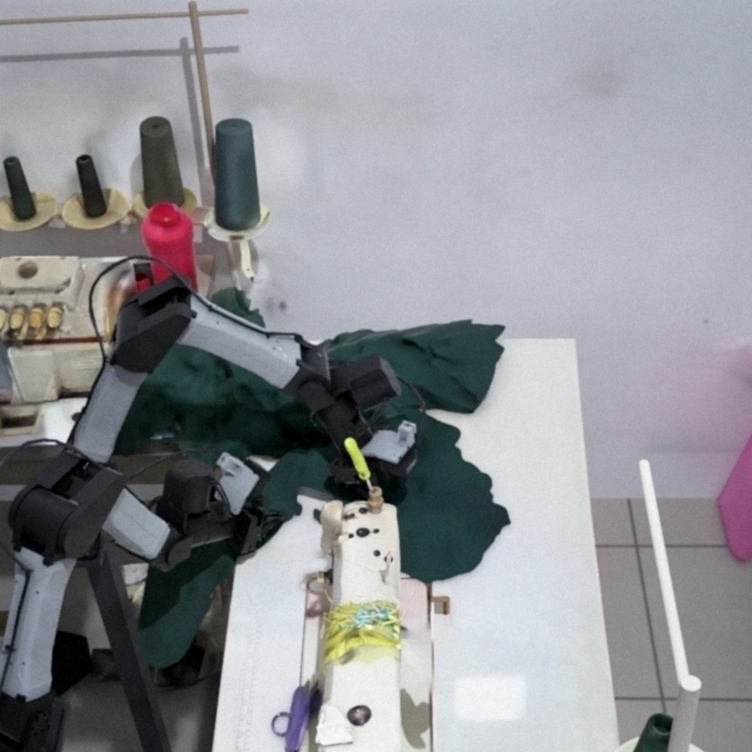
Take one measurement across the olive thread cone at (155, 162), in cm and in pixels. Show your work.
Physical size ≈ 6.5 cm
Endpoints: (141, 163), (178, 161)
Size in the image = √((178 - 141)² + (163 - 161)²) = 37 px
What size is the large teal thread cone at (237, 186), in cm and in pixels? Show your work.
Physical size ≈ 19.3 cm
Endpoints: (237, 118), (237, 230)
Size in the image = 230 - 118 = 112 px
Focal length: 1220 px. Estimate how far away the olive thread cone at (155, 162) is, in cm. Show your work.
Depth = focal length · physical size / size in the image = 1220 · 6.5 / 37 = 214.3 cm
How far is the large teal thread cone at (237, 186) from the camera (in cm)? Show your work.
Depth = focal length · physical size / size in the image = 1220 · 19.3 / 112 = 210.2 cm
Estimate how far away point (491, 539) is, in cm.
185.6
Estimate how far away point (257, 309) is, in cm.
227.3
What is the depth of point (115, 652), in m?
2.193
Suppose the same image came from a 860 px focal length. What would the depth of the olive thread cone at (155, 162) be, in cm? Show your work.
Depth = focal length · physical size / size in the image = 860 · 6.5 / 37 = 151.1 cm
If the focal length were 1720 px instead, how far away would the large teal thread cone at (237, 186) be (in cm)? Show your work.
Depth = focal length · physical size / size in the image = 1720 · 19.3 / 112 = 296.4 cm
